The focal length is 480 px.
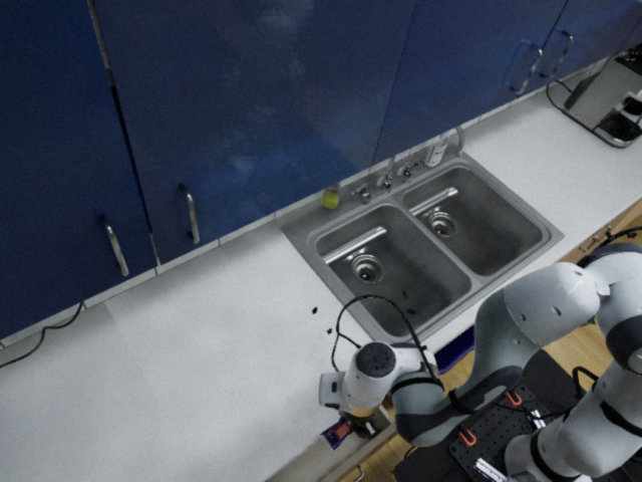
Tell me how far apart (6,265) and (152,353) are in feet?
2.406

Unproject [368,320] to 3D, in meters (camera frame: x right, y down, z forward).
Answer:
(0.136, 0.227, 1.370)

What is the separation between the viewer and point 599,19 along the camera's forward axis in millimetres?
1103

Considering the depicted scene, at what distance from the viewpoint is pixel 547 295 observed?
2.311 ft

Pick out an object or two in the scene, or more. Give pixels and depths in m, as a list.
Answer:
- espresso machine (620, 77): 1.868 m
- cupboard door (630, 43): 1.344 m
- blue cabinet door (469, 72): 0.910 m
- pump bottle (430, 158): 1.765 m

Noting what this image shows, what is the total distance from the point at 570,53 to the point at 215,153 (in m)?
0.942

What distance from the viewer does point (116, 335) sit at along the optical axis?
126.0 cm

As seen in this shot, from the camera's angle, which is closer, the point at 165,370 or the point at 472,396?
the point at 472,396

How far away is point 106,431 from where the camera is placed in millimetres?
1117

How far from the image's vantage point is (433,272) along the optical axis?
1636 millimetres

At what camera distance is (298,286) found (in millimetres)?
1418

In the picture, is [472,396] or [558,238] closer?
[472,396]

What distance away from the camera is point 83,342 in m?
1.238

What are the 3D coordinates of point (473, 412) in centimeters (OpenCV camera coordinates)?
(25.5, 28.6, 80.3)

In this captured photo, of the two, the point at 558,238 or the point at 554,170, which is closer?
the point at 558,238

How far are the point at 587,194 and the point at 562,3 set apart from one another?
1.065 meters

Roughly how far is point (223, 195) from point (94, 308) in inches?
31.12

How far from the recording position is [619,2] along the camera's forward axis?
43.53 inches
